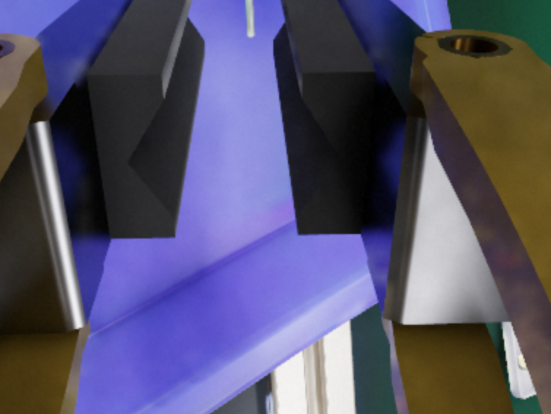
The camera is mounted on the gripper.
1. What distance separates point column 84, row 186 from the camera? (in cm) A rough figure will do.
In camera coordinates, point column 84, row 186 has a depth of 6cm.
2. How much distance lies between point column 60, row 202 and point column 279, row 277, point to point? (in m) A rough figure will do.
The estimated distance from point column 279, row 277 to point column 60, row 202 is 0.16m.
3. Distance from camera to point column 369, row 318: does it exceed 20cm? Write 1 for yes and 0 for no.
1
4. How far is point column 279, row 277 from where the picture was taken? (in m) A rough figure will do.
The range from the camera to point column 279, row 277 is 0.21m.
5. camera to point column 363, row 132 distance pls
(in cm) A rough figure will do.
From the viewpoint of this photo, point column 363, row 132 is 7cm away.
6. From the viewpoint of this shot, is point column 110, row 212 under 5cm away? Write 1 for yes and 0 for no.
0
